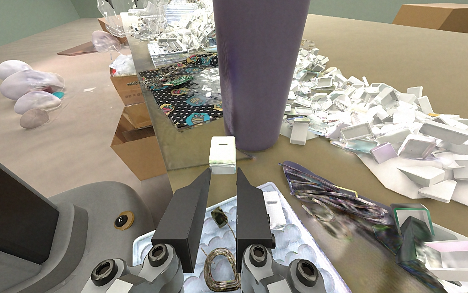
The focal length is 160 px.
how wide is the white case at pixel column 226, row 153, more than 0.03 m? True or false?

False.

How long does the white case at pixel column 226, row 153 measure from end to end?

0.029 m.

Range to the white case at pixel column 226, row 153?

0.109 m.

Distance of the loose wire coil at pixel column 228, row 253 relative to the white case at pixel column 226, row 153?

0.070 m.

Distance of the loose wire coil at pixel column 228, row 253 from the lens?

0.109 m.

